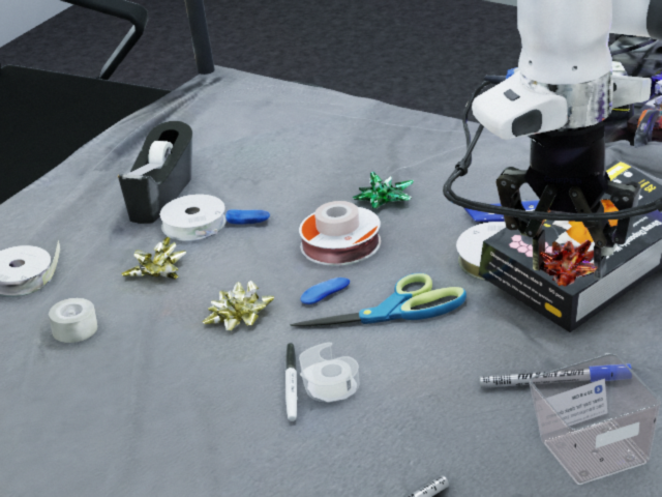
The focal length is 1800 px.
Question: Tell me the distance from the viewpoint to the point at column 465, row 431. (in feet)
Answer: 6.1

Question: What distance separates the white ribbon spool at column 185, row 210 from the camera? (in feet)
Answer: 7.5

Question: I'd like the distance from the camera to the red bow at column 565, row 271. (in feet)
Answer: 5.9

